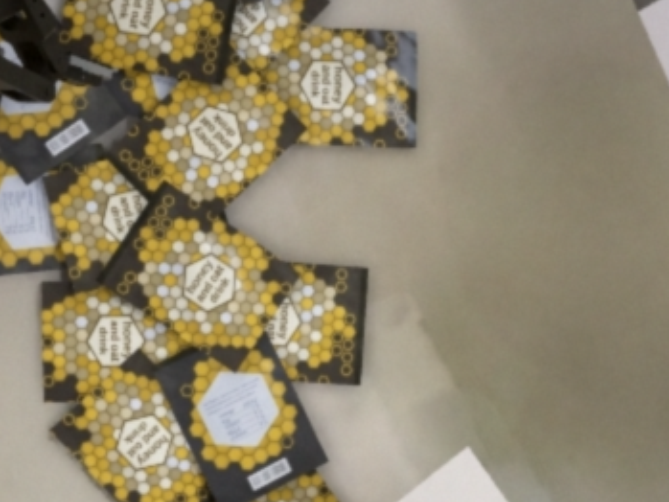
At what distance from the camera does the spot at pixel column 232, row 430 appear (millimetres)? Answer in JSON.
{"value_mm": 735}

Find the depth of the packet at column 152, row 31. Give it in millimetres. Answer in JSON.
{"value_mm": 733}

I want to know how far the spot at pixel column 186, row 194 is from the camera. Give it in millimetres. Answer in JSON.
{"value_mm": 738}

What is the depth value of the spot at pixel column 133, row 462 (millimetres)? Answer in JSON.
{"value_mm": 726}

Find the depth of the spot at pixel column 211, row 491. Give it in millimetres. Answer in JSON.
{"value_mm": 731}

